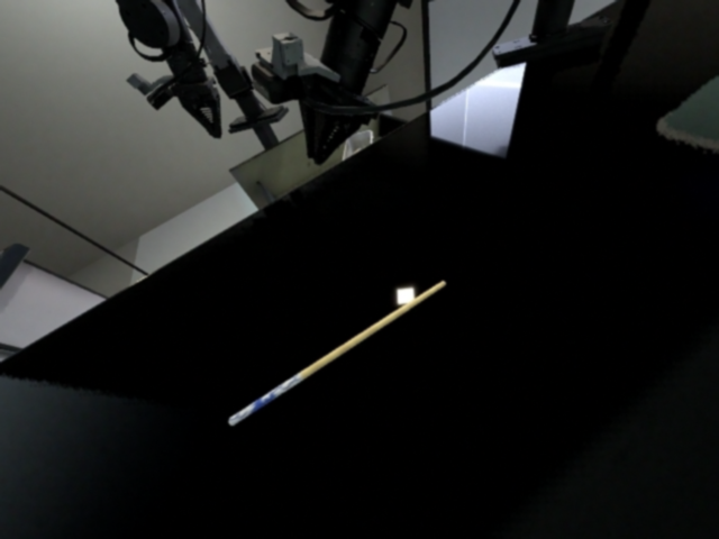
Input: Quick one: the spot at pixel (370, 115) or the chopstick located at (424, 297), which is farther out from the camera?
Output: the spot at pixel (370, 115)
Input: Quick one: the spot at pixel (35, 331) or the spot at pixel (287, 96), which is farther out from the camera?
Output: the spot at pixel (35, 331)
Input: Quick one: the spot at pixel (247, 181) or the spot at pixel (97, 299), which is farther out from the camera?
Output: the spot at pixel (97, 299)
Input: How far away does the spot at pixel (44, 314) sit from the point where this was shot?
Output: about 72.3 centimetres
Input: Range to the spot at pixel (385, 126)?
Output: about 86.1 centimetres
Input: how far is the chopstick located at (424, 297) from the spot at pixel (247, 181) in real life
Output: about 77.1 centimetres
